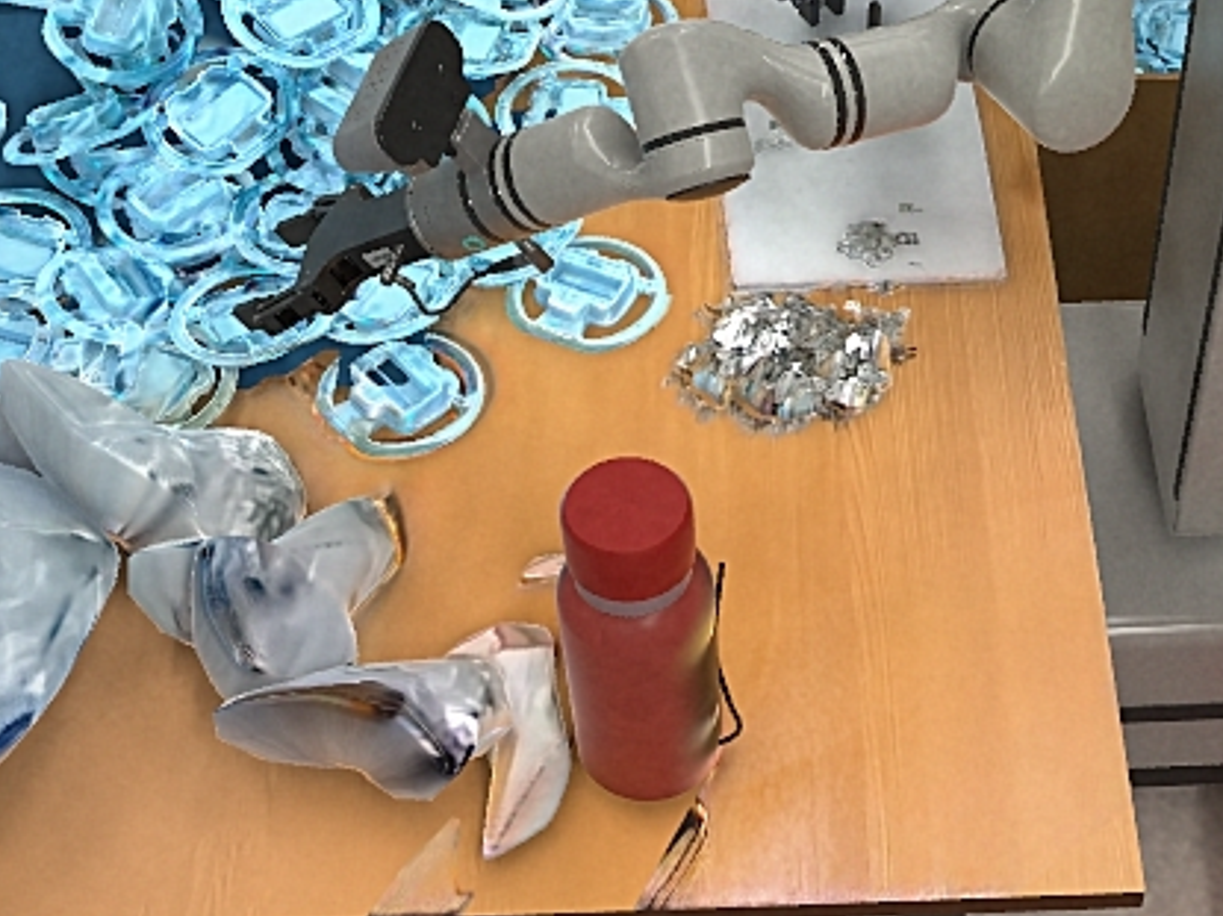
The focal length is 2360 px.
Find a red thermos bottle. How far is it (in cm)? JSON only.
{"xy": [629, 720], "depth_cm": 126.8}
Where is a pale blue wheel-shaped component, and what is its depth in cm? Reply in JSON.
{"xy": [596, 296], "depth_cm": 157.9}
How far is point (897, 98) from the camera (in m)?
1.268
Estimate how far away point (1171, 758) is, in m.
2.114
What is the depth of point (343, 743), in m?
1.306
